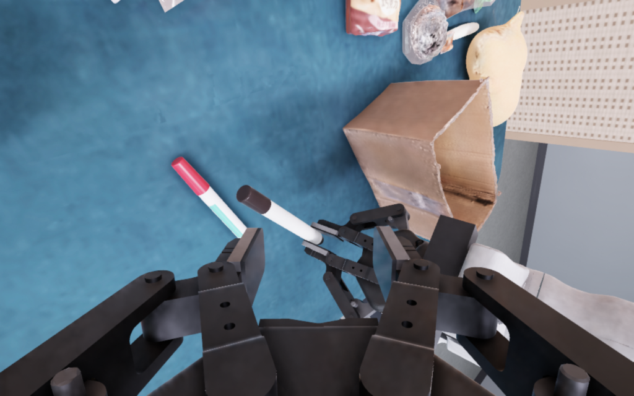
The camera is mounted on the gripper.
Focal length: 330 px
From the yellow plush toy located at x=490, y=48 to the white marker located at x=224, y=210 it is 552 mm.
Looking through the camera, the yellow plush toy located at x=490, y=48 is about 596 mm away.
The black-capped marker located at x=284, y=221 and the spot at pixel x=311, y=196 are 169 mm apart.
